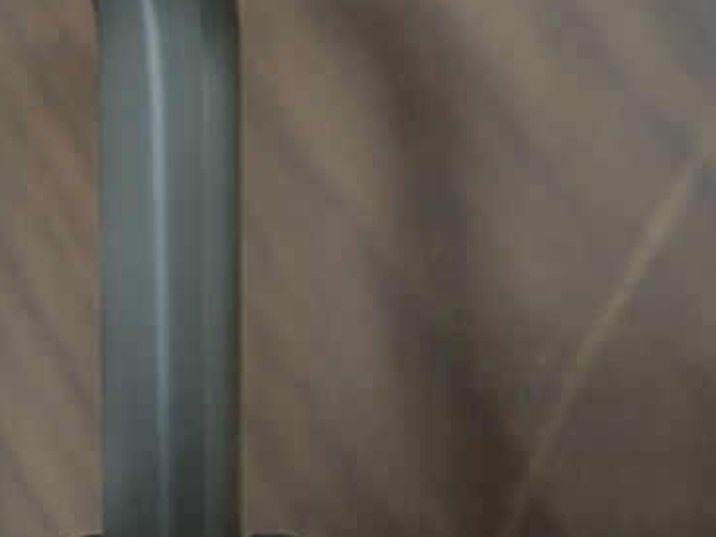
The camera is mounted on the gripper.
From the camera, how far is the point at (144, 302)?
Roughly 71 millimetres.
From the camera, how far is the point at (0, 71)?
Roughly 139 millimetres.
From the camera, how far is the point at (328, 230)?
Roughly 123 millimetres.
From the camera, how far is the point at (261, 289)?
Roughly 127 millimetres.
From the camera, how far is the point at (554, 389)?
Roughly 115 millimetres.
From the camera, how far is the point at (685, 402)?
Roughly 110 millimetres.
